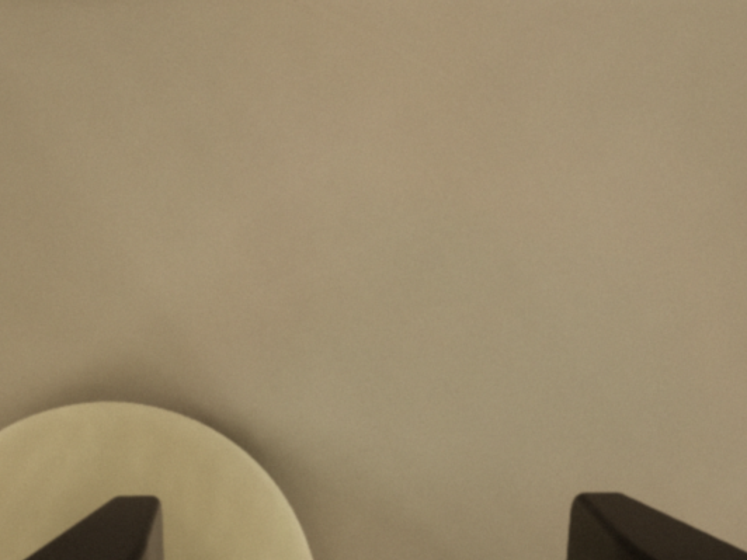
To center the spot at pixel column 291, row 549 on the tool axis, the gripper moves 0.4 cm to the left and 4.6 cm down.
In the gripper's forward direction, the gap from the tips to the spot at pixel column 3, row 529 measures 4.9 cm.
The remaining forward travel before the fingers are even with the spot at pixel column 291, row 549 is 8.4 cm.
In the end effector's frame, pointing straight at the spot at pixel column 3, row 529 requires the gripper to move down.
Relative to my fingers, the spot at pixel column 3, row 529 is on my left.
